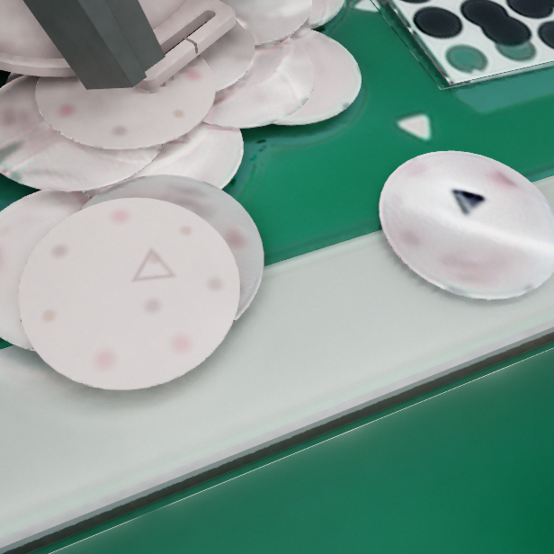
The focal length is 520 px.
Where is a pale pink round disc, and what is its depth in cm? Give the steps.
Location: (115, 287)
Endpoints: (18, 294), (239, 294)
Size in pixels = 239 - 18 = 221 px
Real size ~ 5.0 cm
Depth = focal length * real size / size in pixels = 520 * 5.0 / 221 = 11.8 cm
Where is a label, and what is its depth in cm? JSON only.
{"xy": [446, 218], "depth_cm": 14.1}
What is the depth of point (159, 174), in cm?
14.0
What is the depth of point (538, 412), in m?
0.124
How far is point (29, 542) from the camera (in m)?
0.108
